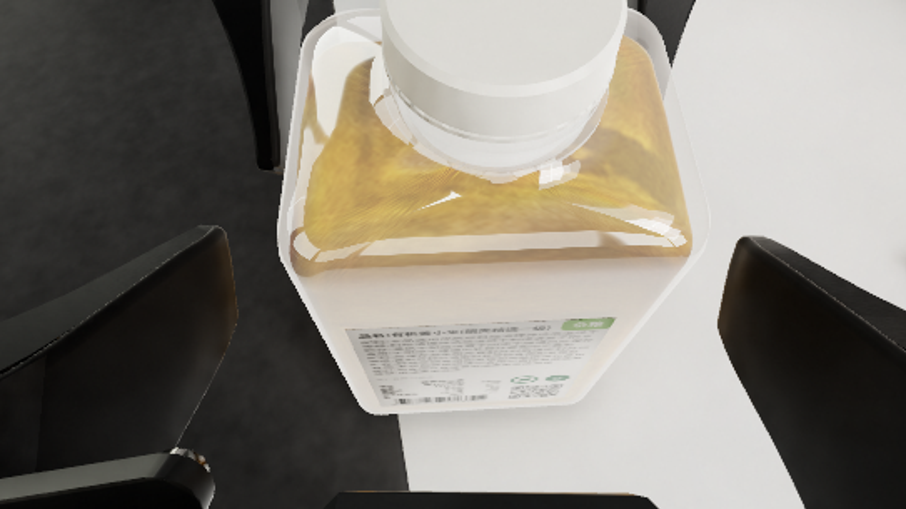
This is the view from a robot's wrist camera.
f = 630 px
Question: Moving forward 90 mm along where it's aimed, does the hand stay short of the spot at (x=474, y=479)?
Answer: No

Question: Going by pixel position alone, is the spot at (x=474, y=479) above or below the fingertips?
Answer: Below

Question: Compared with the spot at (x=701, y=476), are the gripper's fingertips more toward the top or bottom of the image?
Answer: Top

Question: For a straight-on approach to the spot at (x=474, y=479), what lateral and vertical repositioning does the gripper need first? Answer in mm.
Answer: 0 left / 99 down

